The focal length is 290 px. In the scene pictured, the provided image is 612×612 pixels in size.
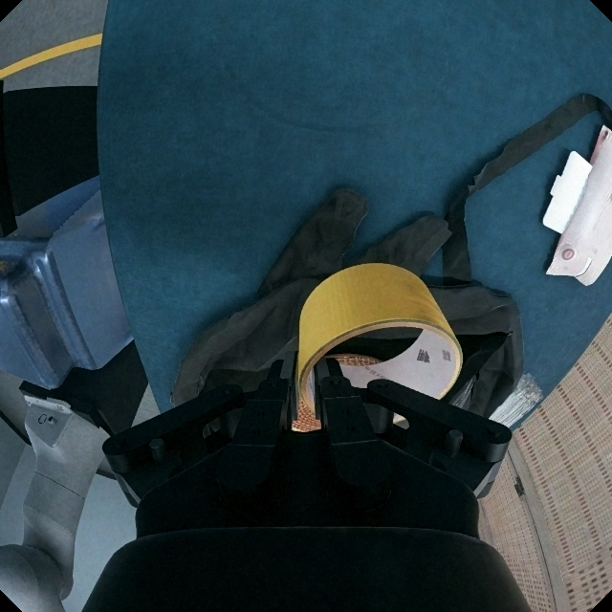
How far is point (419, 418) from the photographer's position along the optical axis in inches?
3.34

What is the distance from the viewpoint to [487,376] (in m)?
0.317

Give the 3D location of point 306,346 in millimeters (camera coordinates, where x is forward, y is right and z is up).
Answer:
(136, 0, -19)

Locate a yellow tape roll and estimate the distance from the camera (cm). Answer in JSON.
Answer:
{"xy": [327, 305], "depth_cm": 14.0}

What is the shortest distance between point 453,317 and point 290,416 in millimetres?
209

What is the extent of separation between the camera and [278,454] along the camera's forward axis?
71 millimetres

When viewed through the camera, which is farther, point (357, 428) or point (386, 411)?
point (386, 411)

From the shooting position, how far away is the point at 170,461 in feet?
0.241

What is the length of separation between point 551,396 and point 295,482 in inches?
28.24

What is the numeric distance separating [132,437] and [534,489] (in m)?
0.725

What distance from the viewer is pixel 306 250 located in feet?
0.715

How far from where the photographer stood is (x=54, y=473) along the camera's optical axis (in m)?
0.289

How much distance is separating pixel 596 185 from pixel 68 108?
59.4 centimetres

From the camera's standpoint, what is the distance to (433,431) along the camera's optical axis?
0.080m

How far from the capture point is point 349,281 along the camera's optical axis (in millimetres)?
144

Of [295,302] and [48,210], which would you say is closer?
[295,302]

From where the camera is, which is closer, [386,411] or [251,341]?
[386,411]

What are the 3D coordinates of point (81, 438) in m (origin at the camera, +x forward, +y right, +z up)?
(0.364, -0.400, -0.236)
